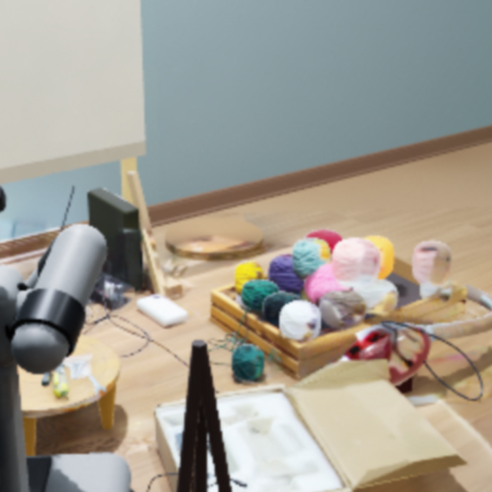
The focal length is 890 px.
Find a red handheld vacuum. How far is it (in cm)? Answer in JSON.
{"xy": [405, 354], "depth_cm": 213.1}
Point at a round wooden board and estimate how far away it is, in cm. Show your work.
Position in the image: (198, 244)
Edge pixels: (165, 240), (263, 240)
Size in pixels = 263 - 165 = 98 px
True size ~ 34.0 cm
Depth = focal length * true size / size in pixels = 890 * 34.0 / 98 = 308.8 cm
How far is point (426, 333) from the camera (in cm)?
219.6
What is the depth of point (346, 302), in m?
2.355
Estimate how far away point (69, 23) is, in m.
2.508
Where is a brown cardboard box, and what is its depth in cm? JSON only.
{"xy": [375, 413], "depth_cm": 195.5}
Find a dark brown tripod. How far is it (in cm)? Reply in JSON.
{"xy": [194, 479], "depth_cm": 137.1}
